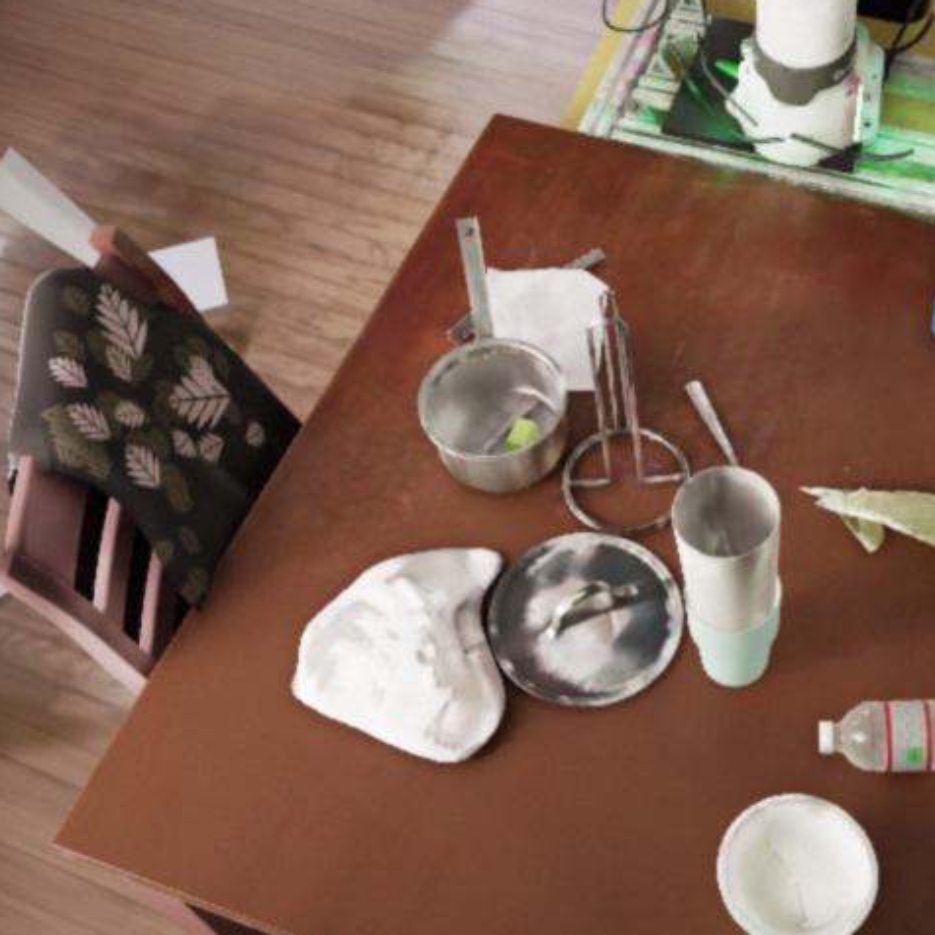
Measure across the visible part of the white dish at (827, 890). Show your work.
Real size ≈ 13.7 cm
Edge pixels: (721, 847), (873, 898)
Size in pixels = √((873 - 721)² + (898 - 847)²) = 160 px
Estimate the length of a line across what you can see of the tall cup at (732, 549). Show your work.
Real size ≈ 8.3 cm
Edge pixels: (677, 549), (777, 549)
Size in pixels = 777 - 677 = 100 px
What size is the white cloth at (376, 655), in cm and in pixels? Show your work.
Real size ≈ 19.1 cm
Edge pixels: (299, 655), (492, 655)
Size in pixels = 492 - 299 = 193 px
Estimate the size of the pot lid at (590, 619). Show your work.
Real size ≈ 19.4 cm
Edge pixels: (489, 619), (683, 619)
Size in pixels = 683 - 489 = 194 px
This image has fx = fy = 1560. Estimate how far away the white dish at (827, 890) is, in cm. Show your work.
Depth = focal length · real size / size in pixels = 1560 · 13.7 / 160 = 133.6 cm
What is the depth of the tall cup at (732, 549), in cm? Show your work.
Depth = focal length · real size / size in pixels = 1560 · 8.3 / 100 = 129.5 cm
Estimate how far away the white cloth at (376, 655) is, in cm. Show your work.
Depth = focal length · real size / size in pixels = 1560 · 19.1 / 193 = 154.4 cm
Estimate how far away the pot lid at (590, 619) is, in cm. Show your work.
Depth = focal length · real size / size in pixels = 1560 · 19.4 / 194 = 156.0 cm
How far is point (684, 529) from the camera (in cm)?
135.1
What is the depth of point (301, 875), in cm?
144.0
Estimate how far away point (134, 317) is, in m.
1.597
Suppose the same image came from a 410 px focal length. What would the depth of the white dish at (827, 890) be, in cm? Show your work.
Depth = focal length · real size / size in pixels = 410 · 13.7 / 160 = 35.1 cm
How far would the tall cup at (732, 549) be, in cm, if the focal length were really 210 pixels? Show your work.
Depth = focal length · real size / size in pixels = 210 · 8.3 / 100 = 17.4 cm
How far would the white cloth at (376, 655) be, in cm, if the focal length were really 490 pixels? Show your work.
Depth = focal length · real size / size in pixels = 490 · 19.1 / 193 = 48.5 cm
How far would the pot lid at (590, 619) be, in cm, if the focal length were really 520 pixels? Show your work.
Depth = focal length · real size / size in pixels = 520 · 19.4 / 194 = 52.0 cm
